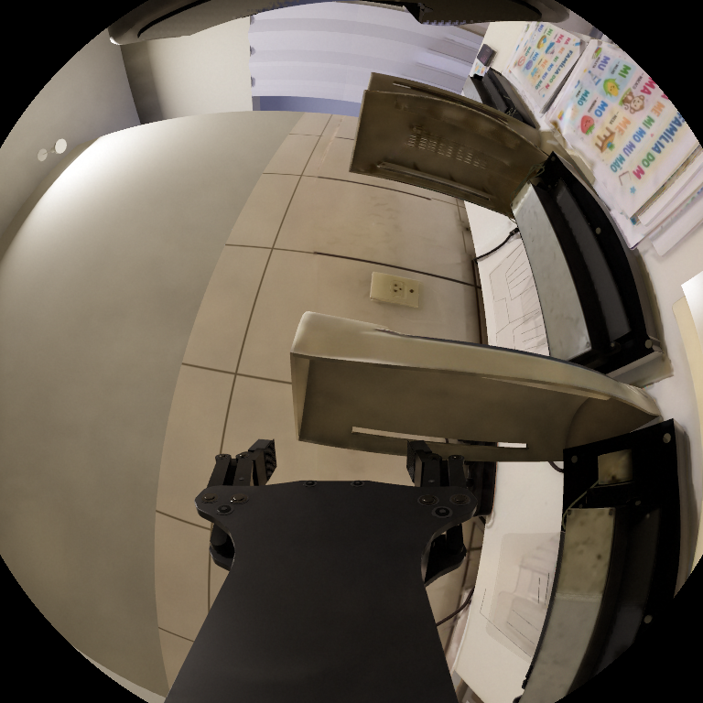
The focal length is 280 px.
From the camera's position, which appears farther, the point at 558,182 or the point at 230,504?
the point at 558,182

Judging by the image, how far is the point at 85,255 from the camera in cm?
56.5

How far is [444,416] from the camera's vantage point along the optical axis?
29.0cm

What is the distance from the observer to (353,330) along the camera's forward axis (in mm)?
149

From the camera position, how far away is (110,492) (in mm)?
391

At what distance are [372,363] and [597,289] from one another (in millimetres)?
316

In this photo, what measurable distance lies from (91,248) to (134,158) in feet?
1.788

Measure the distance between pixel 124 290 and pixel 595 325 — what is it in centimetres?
93.4

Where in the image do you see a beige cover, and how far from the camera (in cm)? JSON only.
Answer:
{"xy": [347, 374], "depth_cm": 27.4}

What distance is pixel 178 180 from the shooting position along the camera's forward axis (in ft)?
2.293

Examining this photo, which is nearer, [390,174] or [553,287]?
[553,287]

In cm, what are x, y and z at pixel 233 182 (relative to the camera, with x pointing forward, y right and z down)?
(71.2, -36.8, -52.9)

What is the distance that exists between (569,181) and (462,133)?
0.223 meters

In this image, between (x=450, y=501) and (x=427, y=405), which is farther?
(x=427, y=405)

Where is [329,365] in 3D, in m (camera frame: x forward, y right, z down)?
(0.268, -0.021, 0.014)

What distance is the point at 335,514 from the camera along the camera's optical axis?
0.071 metres

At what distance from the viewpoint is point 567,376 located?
0.447 feet

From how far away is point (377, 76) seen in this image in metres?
0.342
